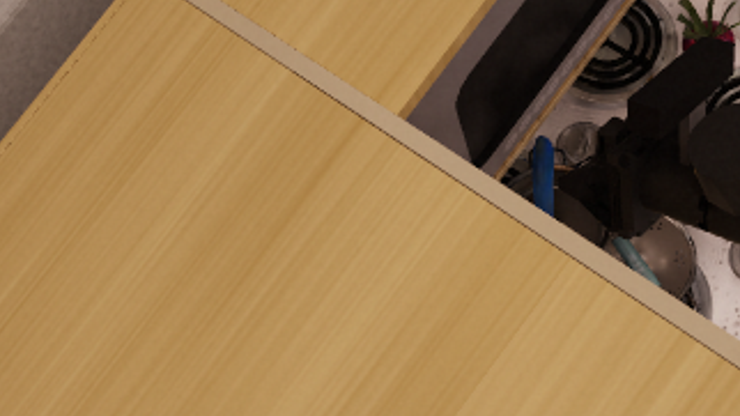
- Tell me how far into the scene the spot at x=587, y=290 sits, measured from the camera. In inches, please. Leave out the unit.
= 13.2
- Tell me: the spot at x=127, y=334 or the spot at x=699, y=201, which is nearer the camera?
= spot at x=127, y=334
- the camera and the spot at x=251, y=168 less than 20 in apart? (yes/no)
= yes
- Estimate how far from the lens the spot at x=249, y=228 is. In inches, please. Leave out the unit.
= 14.8
- From this vantage point, how far off is the spot at x=350, y=155 (inches)? Leave out the unit.
= 14.8
- please estimate depth for the spot at x=90, y=125
In inches, please. Leave out the unit.
= 16.1
- Say how far the spot at x=127, y=334 is from the spot at x=251, y=168. In inches, please. Leave out the unit.
= 3.7
